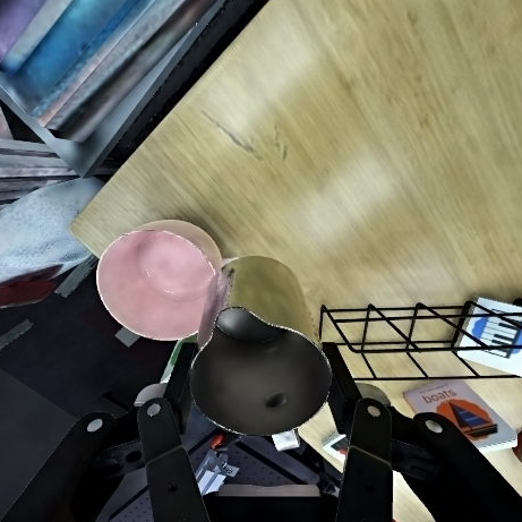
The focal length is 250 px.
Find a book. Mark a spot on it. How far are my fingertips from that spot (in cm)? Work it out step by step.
Where the fingertips would meet: at (257, 350), depth: about 14.4 cm
Book: at (95, 80), depth: about 24.7 cm
Ahead = object depth - fingertip depth = 24.7 - 14.4 = 10.3 cm
Right of the fingertips: about -15.7 cm
Down from the fingertips: about -23.5 cm
Distance = sqrt(ahead^2 + right^2 + down^2) = sqrt(10.3^2 + (-15.7)^2 + (-23.5)^2) = 30.1 cm
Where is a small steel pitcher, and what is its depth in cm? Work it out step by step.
Location: (249, 390)
Edge pixels: (247, 435), (285, 266)
Apparent size = sqrt((285 - 247)^2 + (435 - 266)^2) = 173 px
Actual size: about 10.2 cm
Distance from the camera = focal length * actual size / apparent size = 250 * 10.2 / 173 = 14.7 cm
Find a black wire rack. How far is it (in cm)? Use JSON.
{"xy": [342, 321], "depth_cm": 30.1}
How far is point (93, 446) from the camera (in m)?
0.079
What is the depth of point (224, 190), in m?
0.299
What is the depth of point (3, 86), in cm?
22.8
